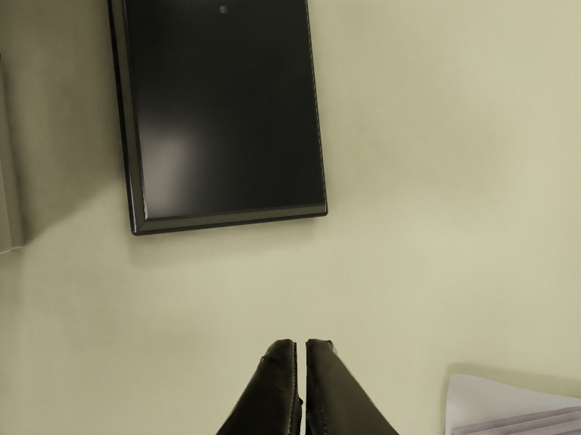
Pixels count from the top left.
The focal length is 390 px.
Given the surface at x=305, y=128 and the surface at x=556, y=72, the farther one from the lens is the surface at x=556, y=72.
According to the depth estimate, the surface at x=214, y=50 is 20.4 centimetres from the camera.
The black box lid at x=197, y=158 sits 19.9 centimetres from the camera.
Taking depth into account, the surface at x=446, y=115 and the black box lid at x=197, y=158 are 20.5 centimetres apart.
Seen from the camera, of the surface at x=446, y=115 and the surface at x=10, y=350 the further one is the surface at x=446, y=115.
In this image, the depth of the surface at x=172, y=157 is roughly 19.4 centimetres.
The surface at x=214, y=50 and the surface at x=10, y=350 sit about 18.3 centimetres from each other.
